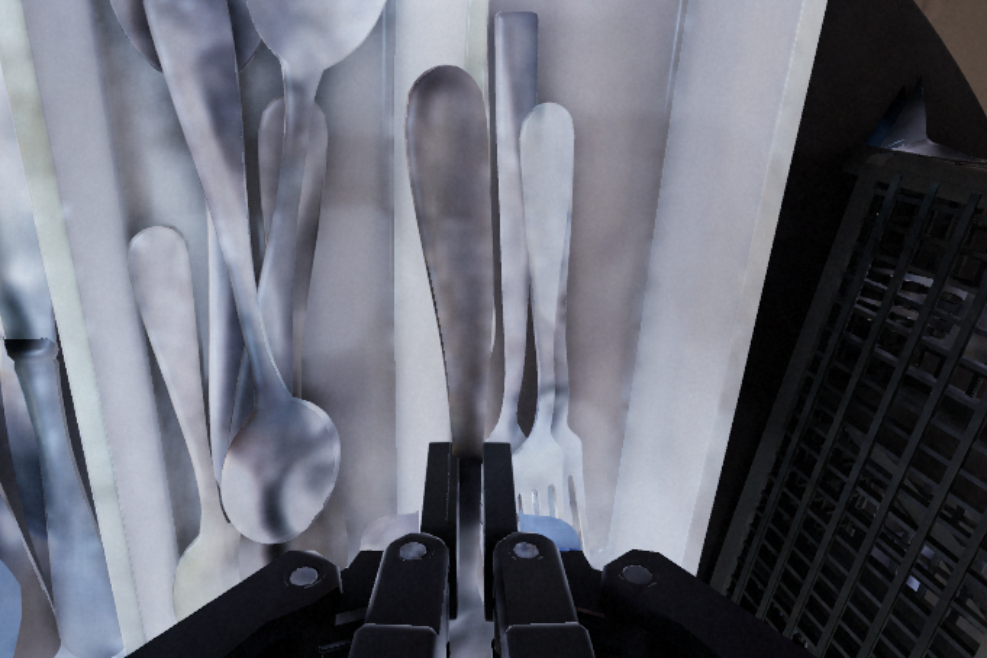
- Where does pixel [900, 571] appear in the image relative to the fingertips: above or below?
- below
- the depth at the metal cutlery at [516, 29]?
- 19.2 cm
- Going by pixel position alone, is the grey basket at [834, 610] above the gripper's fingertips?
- no
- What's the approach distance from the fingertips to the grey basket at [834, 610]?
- 5.6 cm
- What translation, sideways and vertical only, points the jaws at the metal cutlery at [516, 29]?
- right: 1.4 cm, then up: 10.7 cm
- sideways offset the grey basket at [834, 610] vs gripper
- right: 13.6 cm
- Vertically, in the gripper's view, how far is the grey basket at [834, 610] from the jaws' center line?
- down: 9.4 cm
